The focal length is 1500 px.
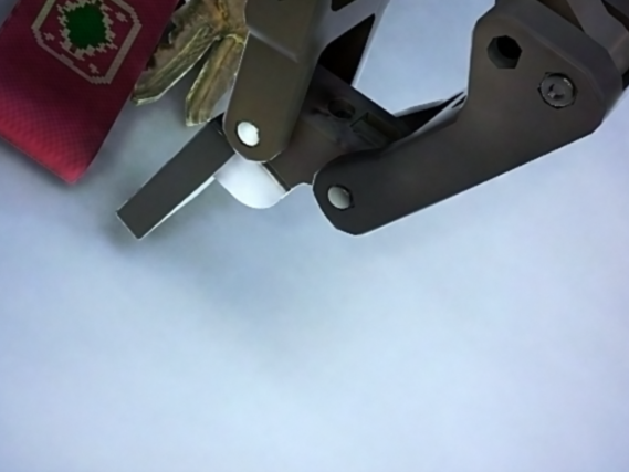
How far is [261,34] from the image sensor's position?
0.798ft

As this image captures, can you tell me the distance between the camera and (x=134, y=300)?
0.296 meters

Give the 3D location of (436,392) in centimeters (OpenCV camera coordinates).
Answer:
(2.7, 3.5, 33.2)

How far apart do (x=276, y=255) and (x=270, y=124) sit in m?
0.072

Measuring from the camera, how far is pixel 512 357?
352mm

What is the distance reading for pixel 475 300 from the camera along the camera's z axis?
13.92 inches

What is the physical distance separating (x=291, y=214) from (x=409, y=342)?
0.039m

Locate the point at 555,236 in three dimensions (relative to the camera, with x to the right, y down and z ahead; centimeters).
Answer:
(6.1, 0.0, 38.2)

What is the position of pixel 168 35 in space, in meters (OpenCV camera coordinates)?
(-0.033, -0.045, 0.335)

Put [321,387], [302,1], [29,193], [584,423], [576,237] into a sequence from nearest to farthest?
1. [302,1]
2. [29,193]
3. [321,387]
4. [584,423]
5. [576,237]

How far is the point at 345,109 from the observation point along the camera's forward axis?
0.265m

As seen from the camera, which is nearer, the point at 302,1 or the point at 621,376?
the point at 302,1

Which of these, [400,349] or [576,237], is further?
[576,237]

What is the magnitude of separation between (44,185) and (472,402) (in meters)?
0.109

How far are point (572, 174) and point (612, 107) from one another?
0.570 feet

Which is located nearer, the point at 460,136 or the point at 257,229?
the point at 460,136

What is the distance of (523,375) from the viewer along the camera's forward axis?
13.83 inches

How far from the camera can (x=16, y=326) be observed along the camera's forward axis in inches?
10.95

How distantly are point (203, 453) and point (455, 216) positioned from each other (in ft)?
0.340

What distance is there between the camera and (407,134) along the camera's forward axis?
0.264 metres

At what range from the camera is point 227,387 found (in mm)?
300

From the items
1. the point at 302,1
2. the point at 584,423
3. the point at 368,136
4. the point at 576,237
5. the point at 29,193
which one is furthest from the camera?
the point at 576,237

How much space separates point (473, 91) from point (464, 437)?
12.2cm
